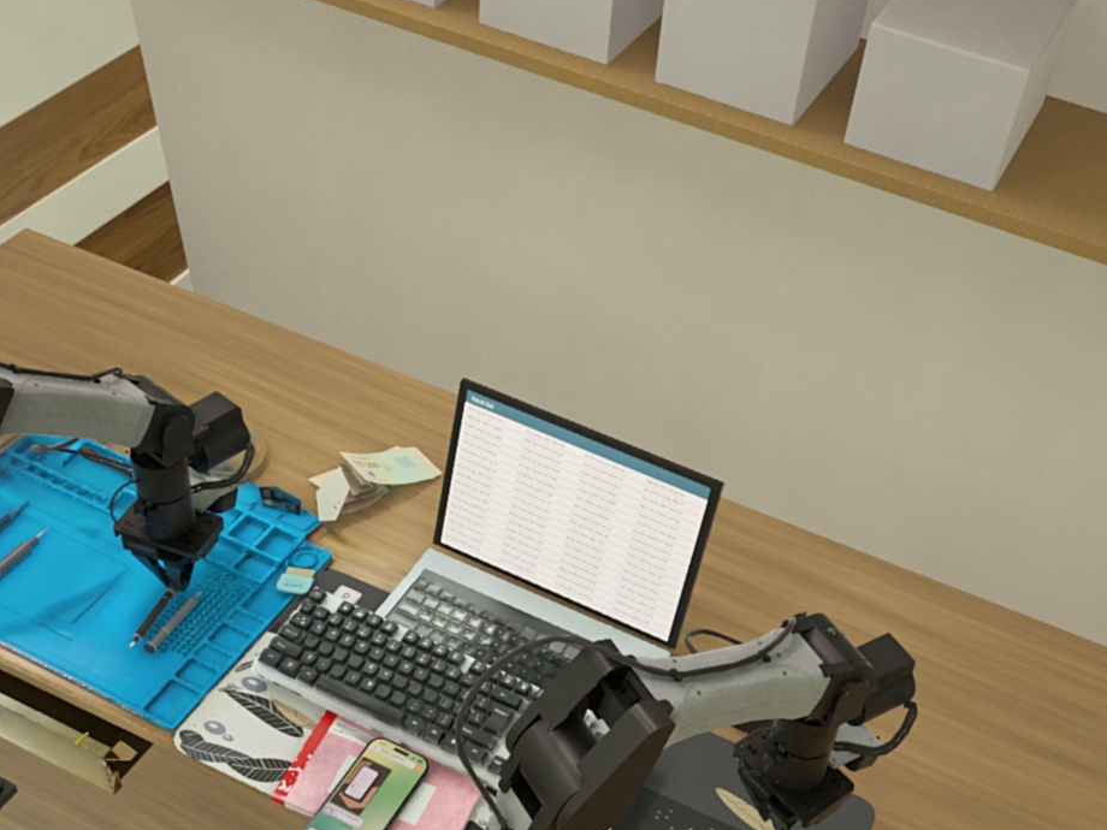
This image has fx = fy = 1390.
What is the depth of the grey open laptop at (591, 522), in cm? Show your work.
Actual size ≈ 32.0 cm
Edge pixels: (446, 464), (700, 566)
Apparent size = √((700 − 446)² + (566 − 464)²) = 274 px
Depth = focal length × actual size ÷ apparent size = 1390 × 32.0 ÷ 274 = 162.3 cm
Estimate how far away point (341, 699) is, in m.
1.483
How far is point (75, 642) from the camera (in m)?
1.547
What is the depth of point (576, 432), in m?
1.515
